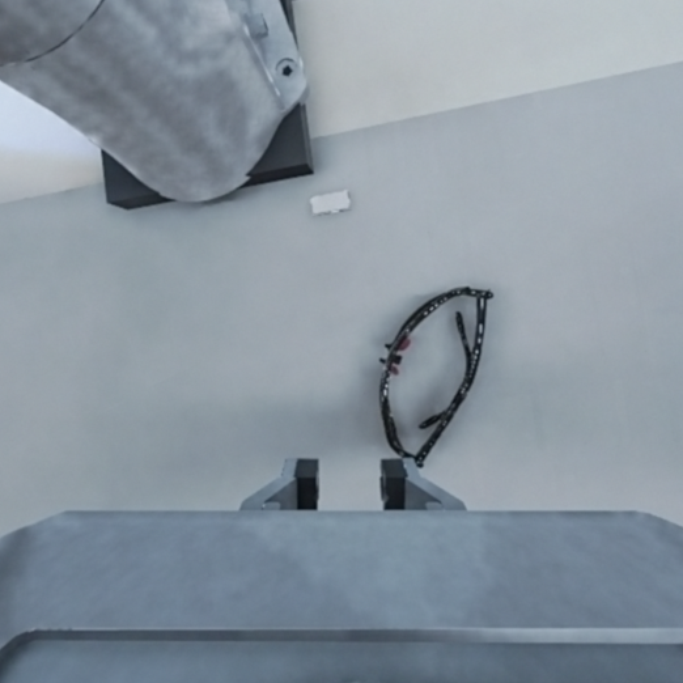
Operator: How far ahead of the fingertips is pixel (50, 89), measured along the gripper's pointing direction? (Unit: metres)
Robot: That'd be 0.017m.
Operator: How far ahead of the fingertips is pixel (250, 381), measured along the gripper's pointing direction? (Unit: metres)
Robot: That'd be 0.133m.
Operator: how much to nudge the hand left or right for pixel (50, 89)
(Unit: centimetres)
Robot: Looks like 13.7cm left.
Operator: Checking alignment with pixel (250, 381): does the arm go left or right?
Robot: Looks like left.
